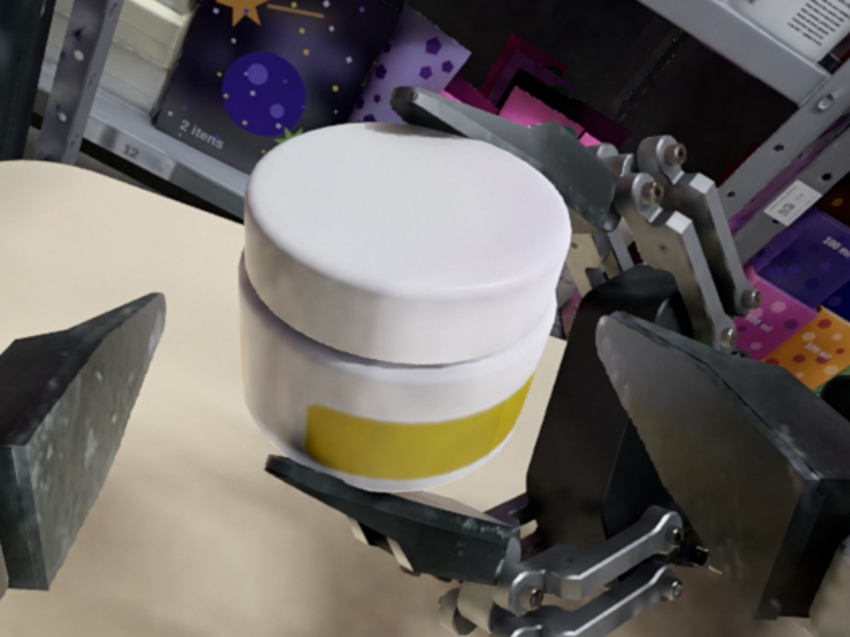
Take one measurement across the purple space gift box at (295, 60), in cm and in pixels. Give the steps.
Real size ≈ 16.4 cm
Endpoints: (197, 11), (357, 91)
Size in pixels = √((357 − 197)² + (91 − 11)²) = 179 px
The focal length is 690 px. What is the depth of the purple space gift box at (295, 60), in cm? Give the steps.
Distance = focal length × real size / size in pixels = 690 × 16.4 / 179 = 63.2 cm
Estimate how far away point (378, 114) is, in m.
0.668
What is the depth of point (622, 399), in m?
0.120
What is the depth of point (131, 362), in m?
0.111
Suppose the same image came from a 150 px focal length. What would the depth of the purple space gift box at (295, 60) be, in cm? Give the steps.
Distance = focal length × real size / size in pixels = 150 × 16.4 / 179 = 13.7 cm
